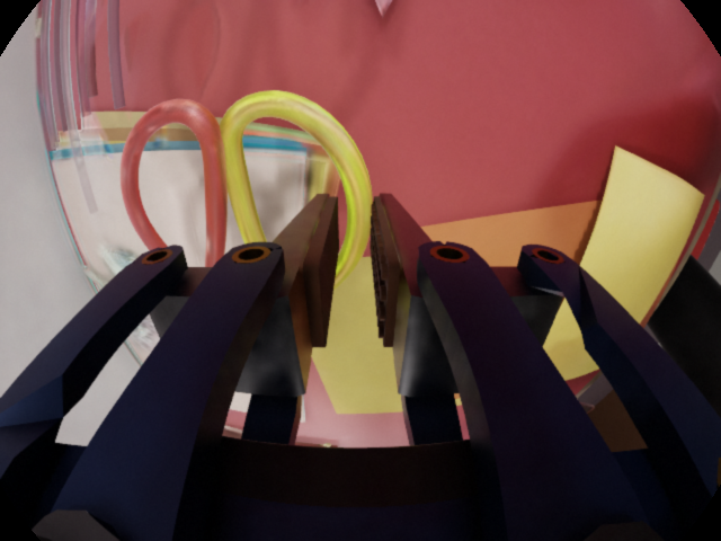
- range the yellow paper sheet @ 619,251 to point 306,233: 0.216 metres
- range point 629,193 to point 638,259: 0.065 metres
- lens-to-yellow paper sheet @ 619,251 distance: 0.149 metres
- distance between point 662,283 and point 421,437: 0.308 metres
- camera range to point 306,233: 0.061 metres
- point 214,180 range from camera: 0.086 metres
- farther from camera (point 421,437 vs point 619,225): point 619,225
